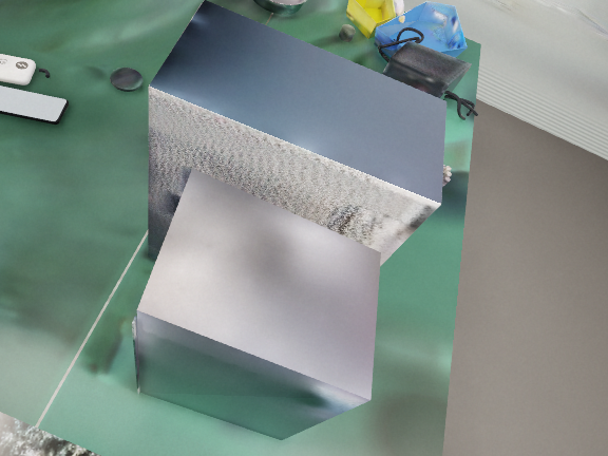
Let me know how far beyond point column 315, row 59 the dark round cap at column 119, row 75 sits along the viewing direction.
a: 67.7 centimetres
b: 41.5 centimetres
c: 25.4 centimetres
d: 110.6 centimetres
Answer:
b
Is the grey box at column 265, row 358 nearer than 17 centimetres to the camera or not?
a: Yes
b: No
Answer:
b
the depth at point column 323, row 52?
a: 59.6 centimetres
b: 30.5 centimetres
Answer:
a
Measure the straight-line distance from point column 217, row 158 to the dark round cap at column 119, row 75.
a: 109.5 centimetres
b: 60.4 centimetres
Answer:
b
